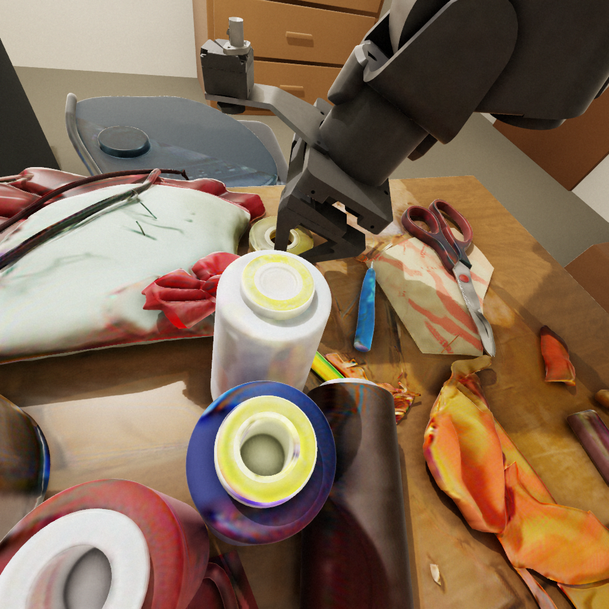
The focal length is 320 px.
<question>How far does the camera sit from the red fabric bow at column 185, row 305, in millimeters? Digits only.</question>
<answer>174</answer>
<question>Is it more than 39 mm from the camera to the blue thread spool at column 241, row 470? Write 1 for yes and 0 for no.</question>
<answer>1</answer>
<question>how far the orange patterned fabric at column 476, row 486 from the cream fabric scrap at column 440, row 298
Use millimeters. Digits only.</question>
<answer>156</answer>
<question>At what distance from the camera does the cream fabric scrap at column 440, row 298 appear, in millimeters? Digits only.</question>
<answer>296</answer>
